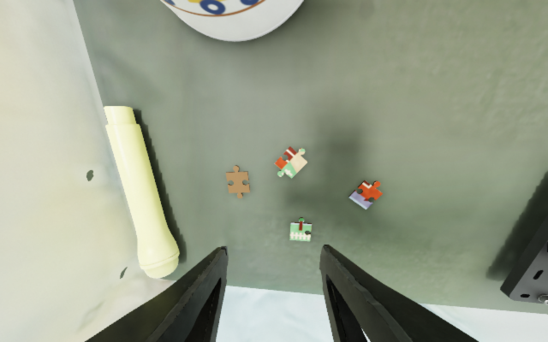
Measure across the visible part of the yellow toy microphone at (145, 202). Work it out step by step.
Real span ≈ 23.5 cm
Edges: (121, 106), (164, 276)
Apparent span = √((164 - 121)² + (276 - 106)²) = 175 px
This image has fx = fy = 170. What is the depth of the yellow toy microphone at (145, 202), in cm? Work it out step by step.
Distance from the camera = focal length × real span / apparent span = 170 × 23.5 / 175 = 22.8 cm
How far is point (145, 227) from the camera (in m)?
0.23
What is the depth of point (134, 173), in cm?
21.0
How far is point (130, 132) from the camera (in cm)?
20.2
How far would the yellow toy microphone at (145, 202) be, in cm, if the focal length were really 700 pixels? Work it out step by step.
Distance from the camera = focal length × real span / apparent span = 700 × 23.5 / 175 = 94.0 cm
